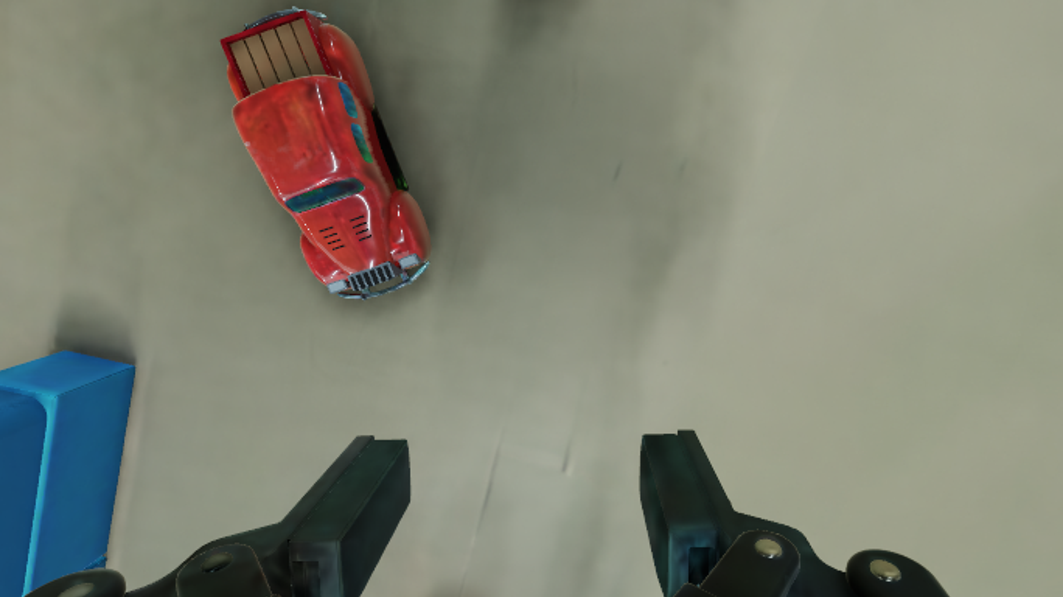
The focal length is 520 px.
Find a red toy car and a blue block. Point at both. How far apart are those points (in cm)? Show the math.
Red toy car: pixel (297, 143), depth ~ 19.0 cm
Blue block: pixel (19, 467), depth ~ 19.7 cm
Offset across the image ~ 16.3 cm
Depth offset = 19.7 - 19.0 = 0.7 cm
Total distance = sqrt(offset across the image**2 + depth offset**2) = sqrt(16.3**2 + 0.7**2) = 16.3 cm
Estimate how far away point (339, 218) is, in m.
0.21
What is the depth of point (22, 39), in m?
0.22
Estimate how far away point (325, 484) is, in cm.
12.6
